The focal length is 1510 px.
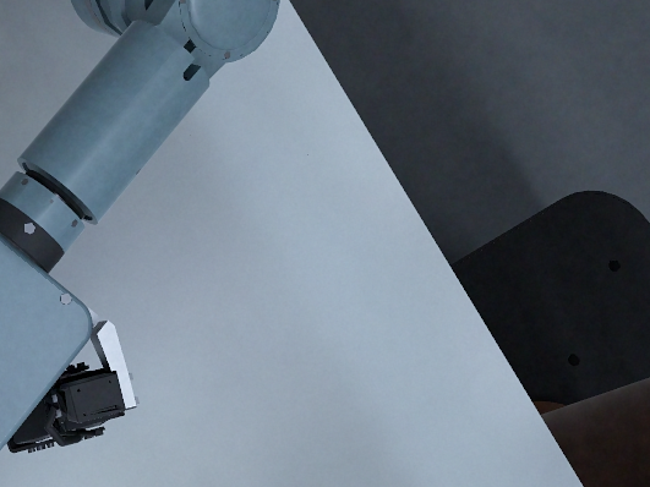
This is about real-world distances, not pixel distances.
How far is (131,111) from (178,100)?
0.03 metres

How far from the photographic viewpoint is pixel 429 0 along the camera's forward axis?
185.4cm

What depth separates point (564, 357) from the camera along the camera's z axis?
4.829ft

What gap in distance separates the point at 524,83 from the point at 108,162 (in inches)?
48.44

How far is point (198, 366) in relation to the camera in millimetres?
909

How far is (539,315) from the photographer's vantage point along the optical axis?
1476mm

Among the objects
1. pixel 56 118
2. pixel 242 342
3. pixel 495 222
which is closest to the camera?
pixel 56 118

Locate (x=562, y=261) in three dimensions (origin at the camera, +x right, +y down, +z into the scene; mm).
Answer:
(233, 18, 1496)

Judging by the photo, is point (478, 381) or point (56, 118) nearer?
point (56, 118)

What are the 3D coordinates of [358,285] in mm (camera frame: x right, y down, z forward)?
(21, 27, 948)

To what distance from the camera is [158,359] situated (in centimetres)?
90.4

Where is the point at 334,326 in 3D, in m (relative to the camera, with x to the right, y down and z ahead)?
(0.006, 0.051, 0.937)

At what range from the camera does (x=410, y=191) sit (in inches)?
70.33

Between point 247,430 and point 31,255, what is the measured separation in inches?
10.57

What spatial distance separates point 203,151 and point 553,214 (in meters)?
0.64

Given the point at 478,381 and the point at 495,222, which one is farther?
the point at 495,222

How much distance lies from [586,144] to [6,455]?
1140 mm

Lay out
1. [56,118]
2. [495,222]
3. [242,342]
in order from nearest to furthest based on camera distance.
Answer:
[56,118], [242,342], [495,222]

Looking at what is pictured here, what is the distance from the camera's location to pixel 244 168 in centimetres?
94.8

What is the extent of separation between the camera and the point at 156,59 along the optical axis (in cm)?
69.7

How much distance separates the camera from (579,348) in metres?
1.48

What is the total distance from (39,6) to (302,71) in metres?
0.17

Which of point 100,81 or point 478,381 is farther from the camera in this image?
point 478,381
